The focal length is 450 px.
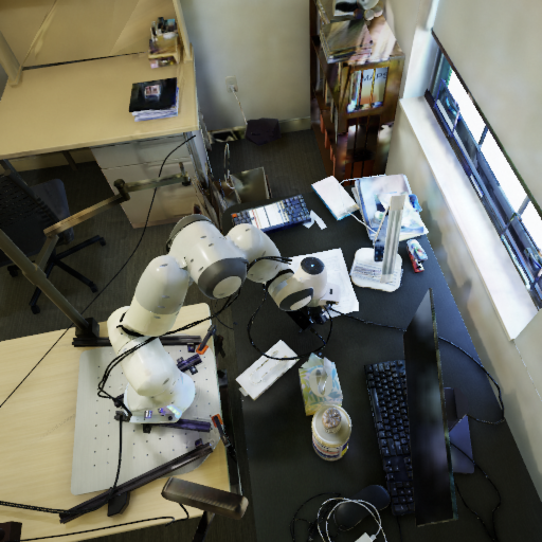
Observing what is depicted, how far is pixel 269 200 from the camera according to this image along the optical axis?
193.7cm

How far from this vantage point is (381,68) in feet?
7.002

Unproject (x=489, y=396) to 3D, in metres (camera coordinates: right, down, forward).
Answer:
(0.686, 0.394, 1.410)

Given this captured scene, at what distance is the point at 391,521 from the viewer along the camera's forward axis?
4.089 ft

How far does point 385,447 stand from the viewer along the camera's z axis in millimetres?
1331

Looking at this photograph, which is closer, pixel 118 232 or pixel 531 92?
pixel 531 92

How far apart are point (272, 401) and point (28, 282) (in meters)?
1.964

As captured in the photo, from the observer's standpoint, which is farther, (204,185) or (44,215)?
(204,185)

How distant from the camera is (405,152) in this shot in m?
2.236

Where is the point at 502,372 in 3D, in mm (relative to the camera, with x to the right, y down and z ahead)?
(810, 354, 1573)

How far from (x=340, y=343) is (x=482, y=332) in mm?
570

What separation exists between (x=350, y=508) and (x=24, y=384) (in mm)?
1132

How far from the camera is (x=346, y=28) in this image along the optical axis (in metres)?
2.117

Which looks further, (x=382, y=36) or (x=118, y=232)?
(x=118, y=232)

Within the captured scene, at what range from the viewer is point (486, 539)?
120.6 centimetres

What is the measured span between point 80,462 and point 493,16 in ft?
6.201

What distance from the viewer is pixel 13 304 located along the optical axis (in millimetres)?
2629
